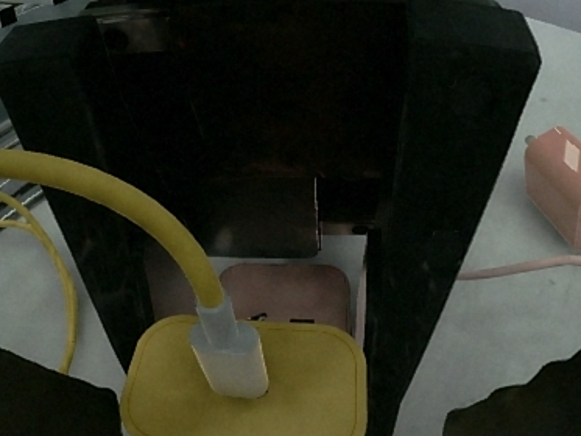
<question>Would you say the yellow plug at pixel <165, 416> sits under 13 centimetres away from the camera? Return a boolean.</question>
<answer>true</answer>
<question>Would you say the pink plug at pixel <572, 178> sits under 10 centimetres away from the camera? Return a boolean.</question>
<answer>false</answer>
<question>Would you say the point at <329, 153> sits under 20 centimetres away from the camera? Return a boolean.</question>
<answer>true</answer>
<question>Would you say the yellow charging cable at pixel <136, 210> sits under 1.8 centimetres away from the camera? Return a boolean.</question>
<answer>false</answer>
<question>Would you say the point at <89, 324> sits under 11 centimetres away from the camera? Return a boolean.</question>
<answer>false</answer>
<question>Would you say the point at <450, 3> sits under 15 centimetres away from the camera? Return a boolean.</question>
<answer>true</answer>
